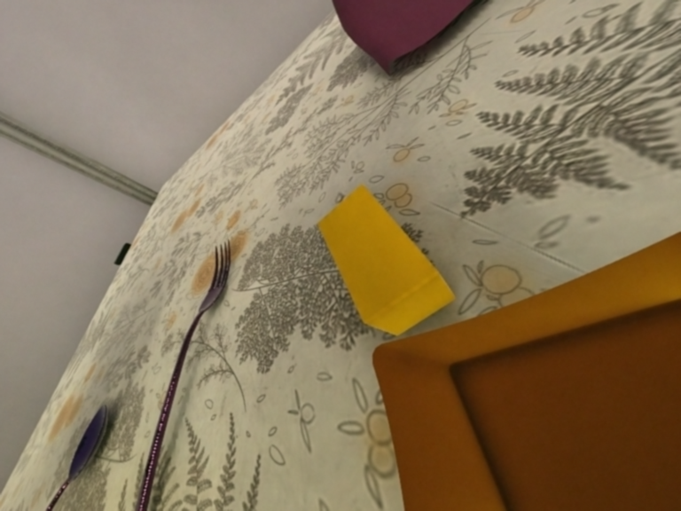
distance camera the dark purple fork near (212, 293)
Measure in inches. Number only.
6.7
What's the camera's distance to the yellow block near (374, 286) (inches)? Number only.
2.6
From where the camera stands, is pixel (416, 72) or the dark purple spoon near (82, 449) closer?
pixel (416, 72)
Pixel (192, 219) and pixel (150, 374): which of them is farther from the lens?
pixel (192, 219)
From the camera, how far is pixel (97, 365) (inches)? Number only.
10.6
